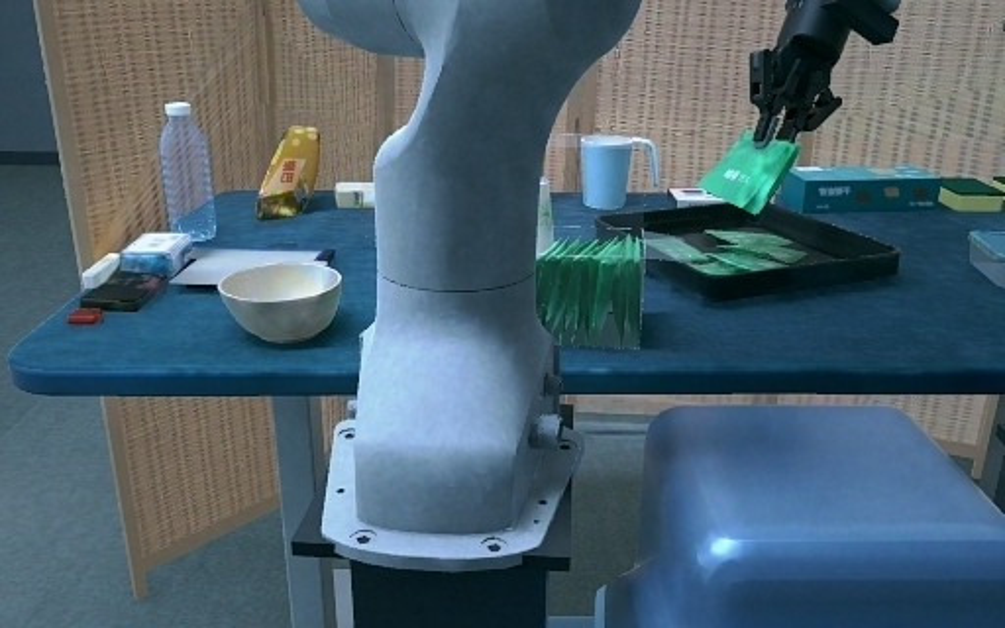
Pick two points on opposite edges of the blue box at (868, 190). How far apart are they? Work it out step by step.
Real size: about 23.0 cm
Edge pixels: (781, 190), (940, 190)
Apparent size = 940 - 781 = 159 px
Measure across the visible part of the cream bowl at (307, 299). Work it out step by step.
Real size: about 10.7 cm
Edge pixels: (223, 303), (339, 303)
Apparent size = 339 - 223 = 116 px
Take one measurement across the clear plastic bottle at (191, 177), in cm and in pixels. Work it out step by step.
Real size: about 5.8 cm
Edge pixels: (163, 181), (209, 175)
Apparent size = sqrt((209 - 163)^2 + (181 - 175)^2) = 46 px
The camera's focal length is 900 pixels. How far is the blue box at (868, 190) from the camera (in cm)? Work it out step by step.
Depth = focal length * real size / apparent size = 900 * 23.0 / 159 = 130.2 cm
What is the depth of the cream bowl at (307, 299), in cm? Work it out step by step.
Depth = focal length * real size / apparent size = 900 * 10.7 / 116 = 83.0 cm
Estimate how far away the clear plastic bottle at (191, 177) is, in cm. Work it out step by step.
Depth = focal length * real size / apparent size = 900 * 5.8 / 46 = 113.5 cm
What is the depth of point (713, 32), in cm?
187.2
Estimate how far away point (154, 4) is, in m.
1.374
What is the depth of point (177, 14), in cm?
140.5
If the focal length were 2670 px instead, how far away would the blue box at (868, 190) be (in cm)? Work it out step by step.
Depth = focal length * real size / apparent size = 2670 * 23.0 / 159 = 386.2 cm
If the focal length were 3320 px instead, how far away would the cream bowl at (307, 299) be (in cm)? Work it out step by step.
Depth = focal length * real size / apparent size = 3320 * 10.7 / 116 = 306.2 cm
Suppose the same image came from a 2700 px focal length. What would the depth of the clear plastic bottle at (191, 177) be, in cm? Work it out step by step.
Depth = focal length * real size / apparent size = 2700 * 5.8 / 46 = 340.4 cm
